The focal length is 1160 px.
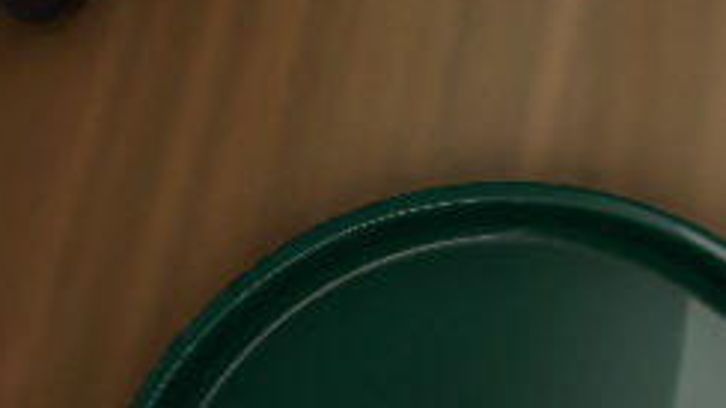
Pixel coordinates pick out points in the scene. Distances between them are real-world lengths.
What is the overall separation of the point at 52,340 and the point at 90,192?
1.7 centimetres

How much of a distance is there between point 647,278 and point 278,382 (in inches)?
1.60

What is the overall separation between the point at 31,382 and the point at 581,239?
0.203ft

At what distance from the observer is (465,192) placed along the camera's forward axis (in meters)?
0.122

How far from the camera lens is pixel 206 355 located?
124 millimetres

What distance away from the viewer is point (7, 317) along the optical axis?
134 millimetres

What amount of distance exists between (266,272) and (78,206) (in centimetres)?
2.7

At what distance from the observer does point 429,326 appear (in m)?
0.124

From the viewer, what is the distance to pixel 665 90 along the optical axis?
0.130 metres

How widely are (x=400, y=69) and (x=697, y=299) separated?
0.141 ft

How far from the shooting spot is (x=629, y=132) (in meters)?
0.130

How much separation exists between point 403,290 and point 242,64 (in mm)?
34

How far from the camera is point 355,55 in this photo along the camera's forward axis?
0.136 metres

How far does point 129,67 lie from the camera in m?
0.140

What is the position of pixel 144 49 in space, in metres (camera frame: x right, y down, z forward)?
(-0.025, -0.018, 0.140)

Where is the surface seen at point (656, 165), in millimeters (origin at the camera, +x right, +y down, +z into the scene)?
(33, -4, 128)

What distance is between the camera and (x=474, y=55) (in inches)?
5.30

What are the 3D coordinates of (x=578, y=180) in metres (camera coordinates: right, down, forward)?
(0.024, -0.003, 0.129)
